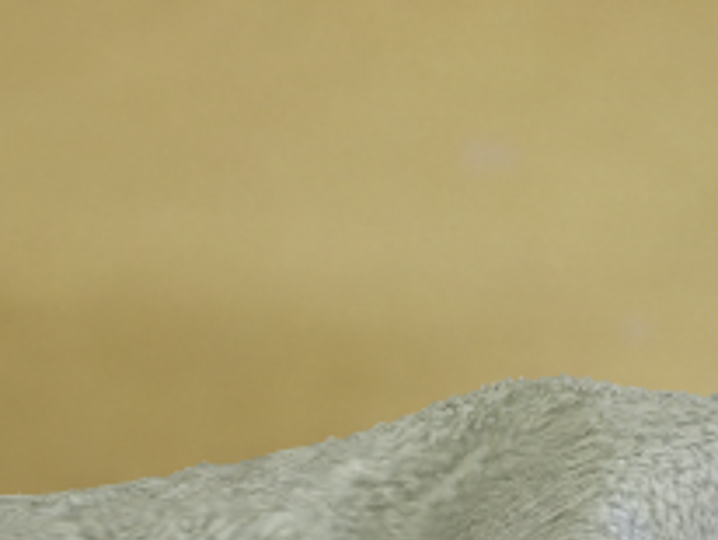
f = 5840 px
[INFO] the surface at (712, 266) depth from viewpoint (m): 1.5
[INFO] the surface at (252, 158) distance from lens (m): 1.6
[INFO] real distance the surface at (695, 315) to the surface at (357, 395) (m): 0.1
